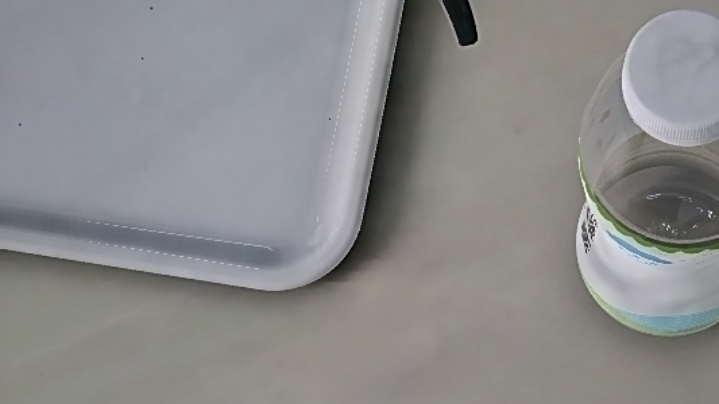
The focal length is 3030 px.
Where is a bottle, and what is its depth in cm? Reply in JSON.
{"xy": [649, 251], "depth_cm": 100.9}
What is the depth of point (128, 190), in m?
1.16
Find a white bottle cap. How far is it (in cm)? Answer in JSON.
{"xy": [673, 57], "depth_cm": 93.3}
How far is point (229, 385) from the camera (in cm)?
113.6
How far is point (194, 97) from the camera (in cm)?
116.6
